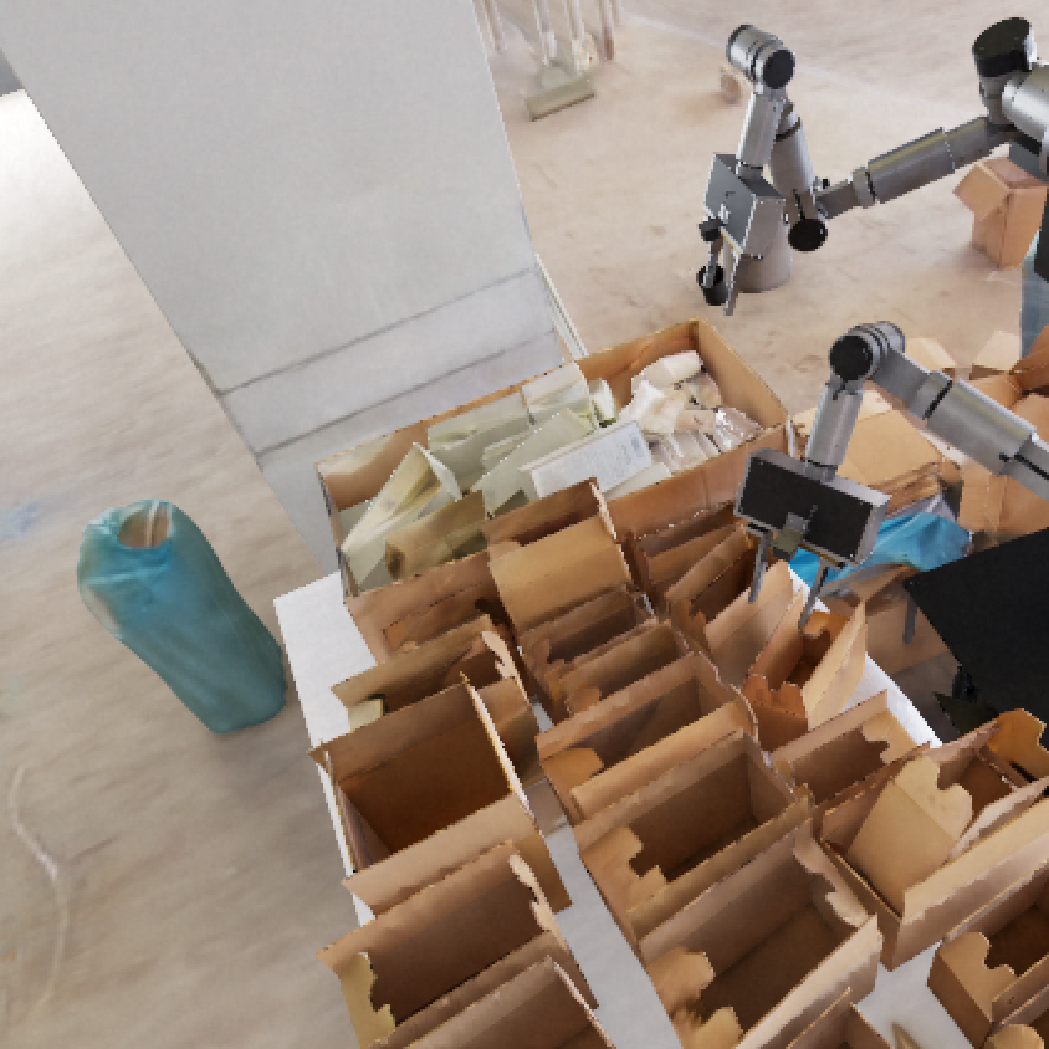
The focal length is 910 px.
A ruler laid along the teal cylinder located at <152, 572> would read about 60 centimeters.
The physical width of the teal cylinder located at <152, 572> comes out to 27 centimeters.
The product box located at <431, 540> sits 128 centimeters from the camera.
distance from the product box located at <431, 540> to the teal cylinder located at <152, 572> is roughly 89 centimeters
